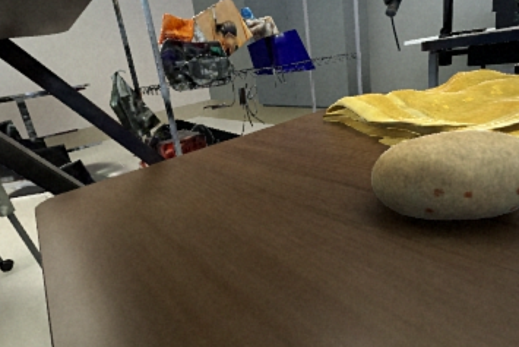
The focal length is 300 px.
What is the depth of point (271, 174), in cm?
20.8
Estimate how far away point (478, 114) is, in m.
0.227
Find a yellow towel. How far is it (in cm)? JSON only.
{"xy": [489, 109], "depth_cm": 23.1}
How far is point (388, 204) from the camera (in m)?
0.136
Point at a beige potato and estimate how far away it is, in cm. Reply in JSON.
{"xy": [415, 176], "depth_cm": 12.3}
